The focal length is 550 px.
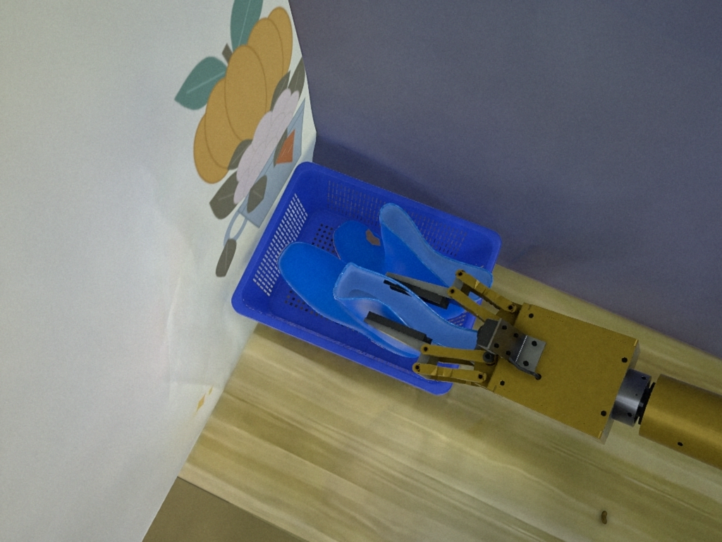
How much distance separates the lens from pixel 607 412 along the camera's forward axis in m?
0.411

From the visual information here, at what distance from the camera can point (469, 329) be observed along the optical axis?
1.751ft

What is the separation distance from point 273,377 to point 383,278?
394 mm

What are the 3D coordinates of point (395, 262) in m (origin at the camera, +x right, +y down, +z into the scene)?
(0.046, -0.011, 0.731)

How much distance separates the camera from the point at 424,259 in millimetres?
753

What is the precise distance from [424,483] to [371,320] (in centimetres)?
39.9

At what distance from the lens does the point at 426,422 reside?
33.60 inches

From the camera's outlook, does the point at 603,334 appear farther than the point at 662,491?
No

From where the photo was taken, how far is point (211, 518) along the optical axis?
0.808 meters

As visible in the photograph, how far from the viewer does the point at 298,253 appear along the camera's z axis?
76.2 centimetres

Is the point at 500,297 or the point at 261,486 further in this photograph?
the point at 261,486

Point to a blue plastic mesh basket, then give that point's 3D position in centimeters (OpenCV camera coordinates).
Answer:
[486,250], at (19.5, -3.1, 84.9)

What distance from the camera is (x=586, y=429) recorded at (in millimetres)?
413

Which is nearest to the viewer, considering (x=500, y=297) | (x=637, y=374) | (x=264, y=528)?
(x=637, y=374)

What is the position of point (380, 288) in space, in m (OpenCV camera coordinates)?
(0.023, 0.020, 0.649)

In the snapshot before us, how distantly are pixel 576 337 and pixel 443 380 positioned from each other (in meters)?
0.128

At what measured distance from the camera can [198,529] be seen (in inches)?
31.64

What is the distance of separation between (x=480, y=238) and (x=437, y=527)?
1.434 ft
